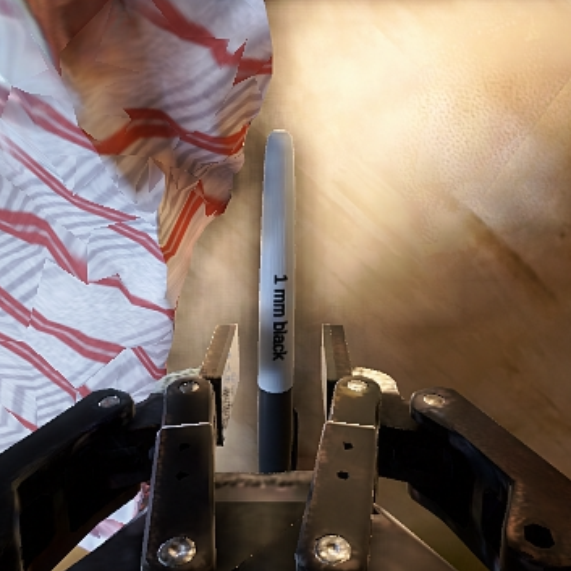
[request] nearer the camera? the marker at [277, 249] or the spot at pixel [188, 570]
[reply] spot at pixel [188, 570]
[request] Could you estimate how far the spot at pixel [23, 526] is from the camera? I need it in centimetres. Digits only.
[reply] 14
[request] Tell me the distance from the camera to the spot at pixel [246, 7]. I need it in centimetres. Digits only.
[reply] 15
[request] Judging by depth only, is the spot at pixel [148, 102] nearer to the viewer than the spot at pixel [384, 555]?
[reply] no
